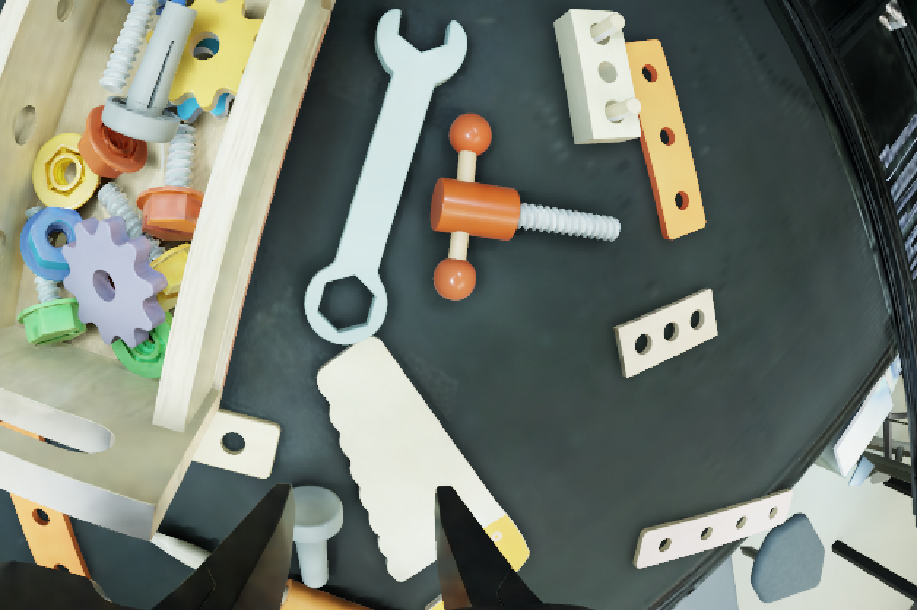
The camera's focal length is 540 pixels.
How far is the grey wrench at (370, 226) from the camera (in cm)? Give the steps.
Real span ≈ 14.1 cm
Edges: (339, 344), (418, 51)
Apparent span = √((418 − 339)² + (344 − 51)²) = 303 px
Distance = focal length × real span / apparent span = 540 × 14.1 / 303 = 25.1 cm
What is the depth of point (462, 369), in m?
0.26
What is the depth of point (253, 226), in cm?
23.0
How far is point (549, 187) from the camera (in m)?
0.26
